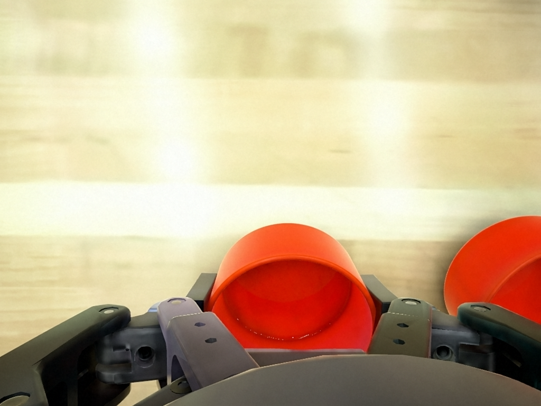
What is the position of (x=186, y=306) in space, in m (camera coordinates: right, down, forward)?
(-0.025, 0.031, 0.110)

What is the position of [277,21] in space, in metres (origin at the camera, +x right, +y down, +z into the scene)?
(0.004, -0.089, 0.182)

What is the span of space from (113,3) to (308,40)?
0.097 m

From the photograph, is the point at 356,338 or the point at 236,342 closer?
the point at 236,342

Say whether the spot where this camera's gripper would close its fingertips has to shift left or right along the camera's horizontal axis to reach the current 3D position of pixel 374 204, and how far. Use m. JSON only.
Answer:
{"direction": "right", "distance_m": 0.046}

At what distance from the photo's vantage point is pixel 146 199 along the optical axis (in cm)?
18.7

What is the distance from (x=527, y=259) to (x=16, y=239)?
23.2 cm

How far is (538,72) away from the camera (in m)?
0.185

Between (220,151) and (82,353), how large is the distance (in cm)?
11.0

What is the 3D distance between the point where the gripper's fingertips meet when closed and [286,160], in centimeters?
6.5

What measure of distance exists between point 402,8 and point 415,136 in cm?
6.3

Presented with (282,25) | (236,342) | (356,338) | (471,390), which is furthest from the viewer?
(282,25)

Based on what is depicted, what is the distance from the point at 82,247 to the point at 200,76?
0.105 meters

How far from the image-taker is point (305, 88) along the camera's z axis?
184mm

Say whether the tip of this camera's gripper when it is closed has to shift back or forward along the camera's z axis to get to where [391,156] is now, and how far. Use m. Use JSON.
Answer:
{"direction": "forward", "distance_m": 0.023}

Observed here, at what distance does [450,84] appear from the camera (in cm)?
18.5

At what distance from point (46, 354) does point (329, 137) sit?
0.148m

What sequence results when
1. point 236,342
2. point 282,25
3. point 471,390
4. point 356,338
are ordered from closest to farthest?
point 471,390 < point 236,342 < point 356,338 < point 282,25

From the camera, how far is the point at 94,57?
18.2 centimetres

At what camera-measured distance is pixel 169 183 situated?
187 millimetres

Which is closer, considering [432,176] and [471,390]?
[471,390]

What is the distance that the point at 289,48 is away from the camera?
183mm

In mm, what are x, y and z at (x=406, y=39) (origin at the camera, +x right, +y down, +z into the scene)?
(67, -81, 183)

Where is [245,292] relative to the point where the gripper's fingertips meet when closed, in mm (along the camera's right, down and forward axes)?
(-18, -1, -3)

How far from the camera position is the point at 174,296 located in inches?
7.51

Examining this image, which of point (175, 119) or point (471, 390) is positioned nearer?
point (471, 390)

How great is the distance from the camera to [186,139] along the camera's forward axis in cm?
18.5
